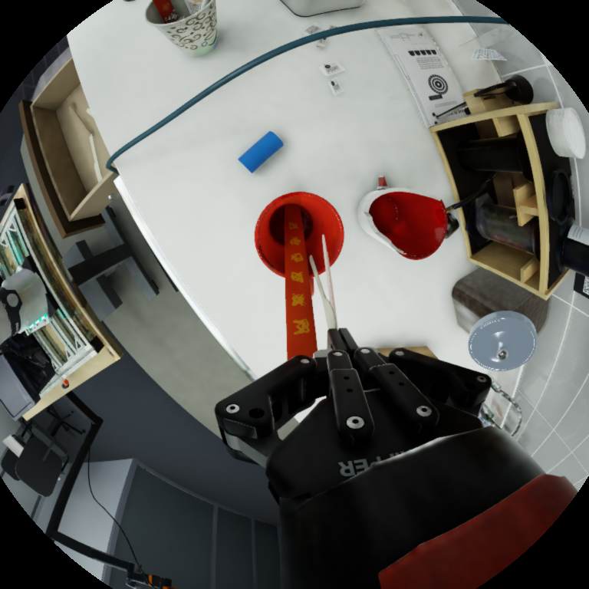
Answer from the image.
How far is the power cord located at 251,64 from the white red lined cup located at 419,237? (Unit: m)
0.286

What's the distance to the white red lined cup located at 419,237 from the camera position? (Unit: m)
0.282

Looking at this photo, what's the depth of the patterned paper cup located at 189,47? (Unit: m)
0.173

Guess how far pixel 367,188 is from the lens. (Unit: m)
0.321

Distance of pixel 224,402 from camera < 0.2 m? (Y/N)
Y.

From the camera's viewpoint, is the power cord located at 251,64 closer in than pixel 111,211? (Y/N)
Y.

